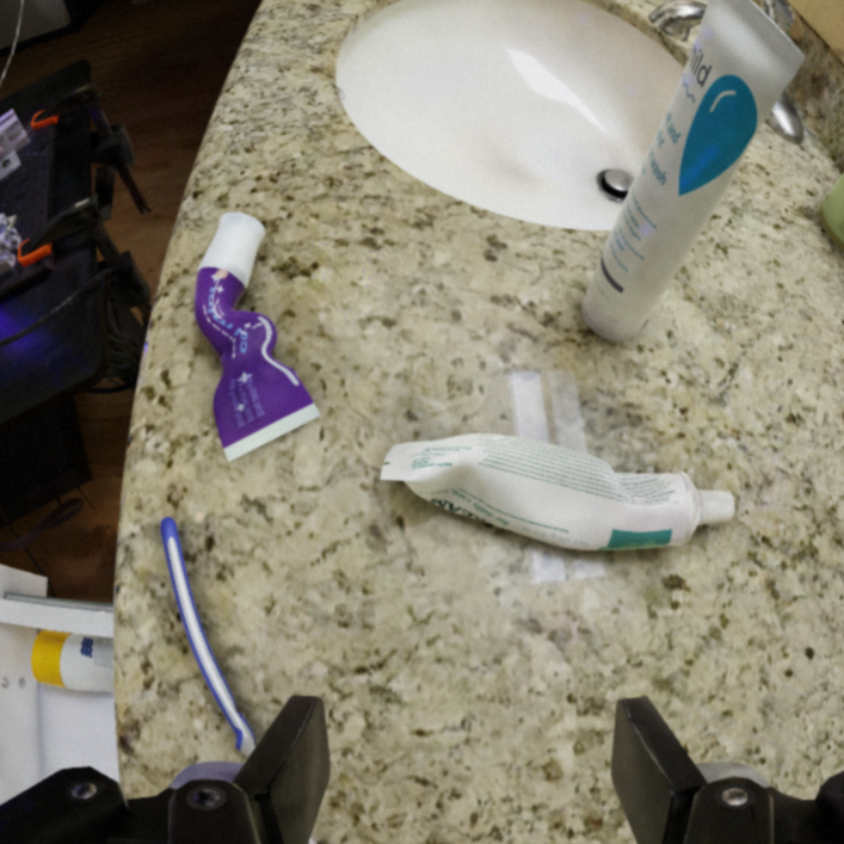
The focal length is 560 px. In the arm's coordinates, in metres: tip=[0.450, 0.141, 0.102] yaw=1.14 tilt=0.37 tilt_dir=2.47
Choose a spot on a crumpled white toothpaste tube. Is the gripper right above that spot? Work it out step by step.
Crumpled white toothpaste tube: pixel (499, 478)
Spot straight below the gripper: (445, 684)
Offset right in the image ≈ 0.021 m
Offset up in the image ≈ 0.087 m
Image right, in the arm's axes = (cos(yaw), sin(yaw)) = (cos(1.14), sin(1.14)) = (0.418, 0.909)
Image up, in the arm's axes = (-sin(yaw), cos(yaw)) = (-0.909, 0.418)
Move = offset right × image right + offset up × image up = 0.021 × (0.418, 0.909) + 0.087 × (-0.909, 0.418) = (-0.070, 0.055) m
New position = tip + move = (0.450, 0.141) + (-0.070, 0.055) = (0.380, 0.196) m
Distance to move = √((-0.070)² + 0.055²) = 0.089 m
Lined up (within 0.02 m)? 0.089 ≥ 0.02, so no
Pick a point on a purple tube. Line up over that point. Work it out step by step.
Purple tube: pixel (244, 412)
Spot straight below the gripper: (445, 684)
Offset right in the image ≈ -0.101 m
Offset up in the image ≈ 0.124 m
Image right, in the arm's axes = (cos(yaw), sin(yaw)) = (cos(1.14), sin(1.14)) = (0.418, 0.909)
Image up, in the arm's axes = (-sin(yaw), cos(yaw)) = (-0.909, 0.418)
Move = offset right × image right + offset up × image up = -0.101 × (0.418, 0.909) + 0.124 × (-0.909, 0.418) = (-0.155, -0.040) m
New position = tip + move = (0.450, 0.141) + (-0.155, -0.040) = (0.295, 0.101) m
Distance to move = √((-0.155)² + (-0.040)²) = 0.160 m
Already lined up (within 0.02 m)? 0.160 ≥ 0.02, so no
